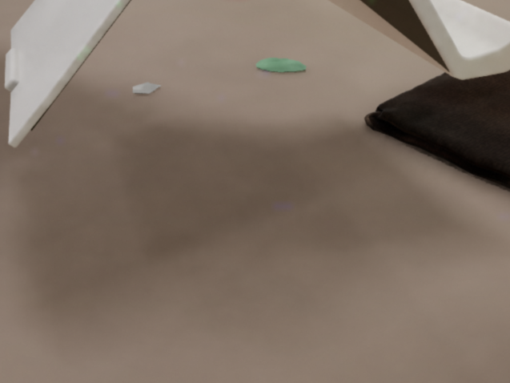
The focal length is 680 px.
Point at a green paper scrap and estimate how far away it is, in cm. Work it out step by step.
Location: (295, 66)
Edges: (256, 64), (303, 64)
Span in pixels = 303 - 256 = 47 px
Real span ≈ 2.8 cm
Depth = focal length × real span / span in pixels = 680 × 2.8 / 47 = 40.5 cm
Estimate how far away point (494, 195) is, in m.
0.26
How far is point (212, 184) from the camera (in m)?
0.27
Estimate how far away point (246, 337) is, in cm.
19.3
